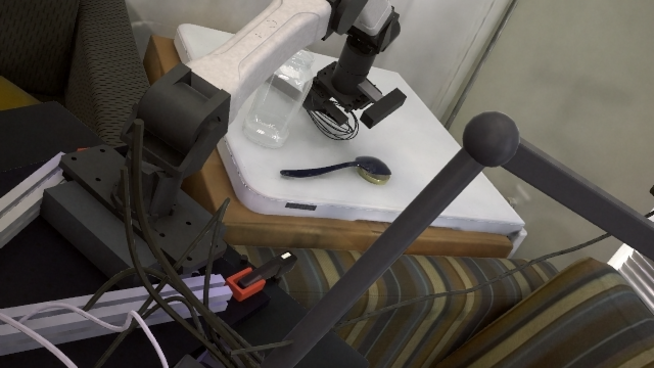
Looking through the camera, the dark blue spoon at (371, 163) is about 1.22 meters away.
Point (58, 231) sits 0.70 meters from the camera.
The dark blue spoon at (371, 163) lies at a distance from point (221, 171) of about 0.27 meters.
Along the camera's viewing axis, point (221, 171) is 1.13 meters out.
From the lens, point (363, 126) is about 1.41 meters away.
